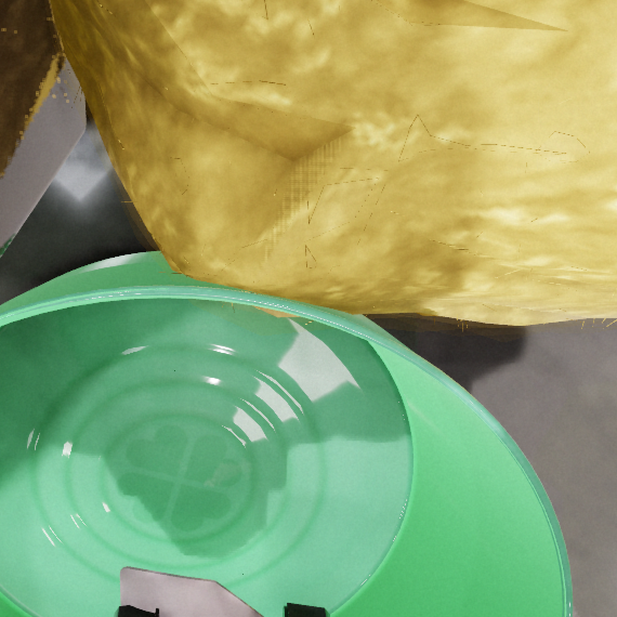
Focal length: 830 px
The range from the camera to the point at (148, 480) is 0.165 m.
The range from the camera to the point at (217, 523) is 0.171 m.
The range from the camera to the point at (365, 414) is 0.165 m.
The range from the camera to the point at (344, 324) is 0.106 m.
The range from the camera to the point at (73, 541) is 0.170 m.
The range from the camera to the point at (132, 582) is 0.125 m.
